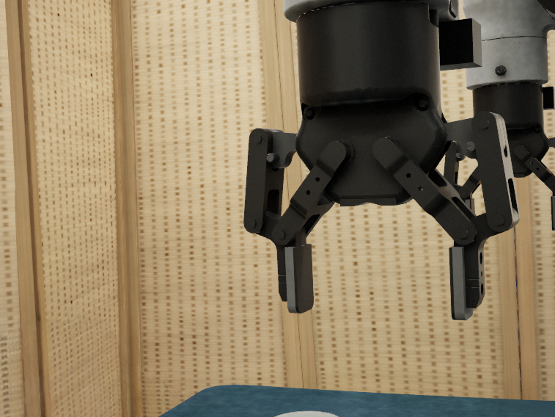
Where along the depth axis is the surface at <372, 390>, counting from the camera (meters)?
1.78
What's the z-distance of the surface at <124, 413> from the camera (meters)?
1.90
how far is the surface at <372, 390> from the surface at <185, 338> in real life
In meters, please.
0.48
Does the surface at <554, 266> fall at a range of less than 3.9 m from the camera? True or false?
True
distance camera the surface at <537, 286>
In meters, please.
1.66
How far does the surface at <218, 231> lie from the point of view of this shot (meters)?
1.87
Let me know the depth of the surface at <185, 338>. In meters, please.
1.90
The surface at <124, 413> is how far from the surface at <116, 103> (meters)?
0.77
